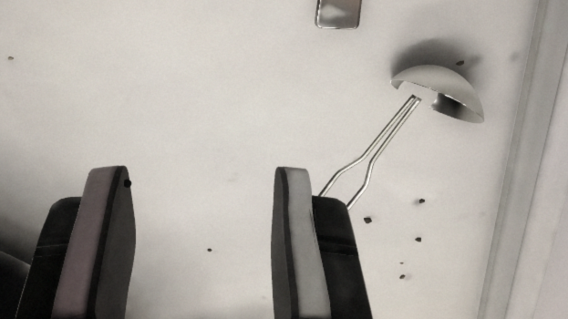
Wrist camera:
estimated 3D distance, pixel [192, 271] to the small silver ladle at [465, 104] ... 16 cm
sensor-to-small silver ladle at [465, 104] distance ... 25 cm
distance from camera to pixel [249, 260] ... 34 cm
